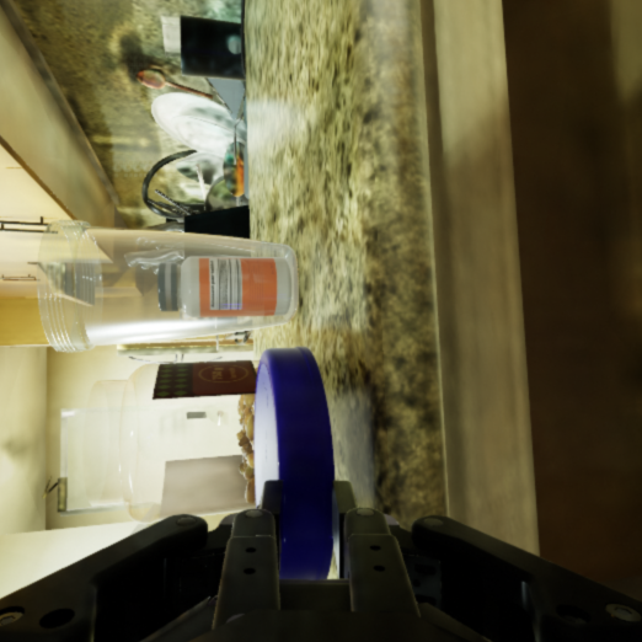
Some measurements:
1. How far is it, along the gripper's heading, from the fingertips to the clear plastic container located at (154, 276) (mm)?
147
2. how much do i slide the jaws over and up or down so they're lined up on the clear plastic container
[mm] Count right and up as positive.
(-107, +106)
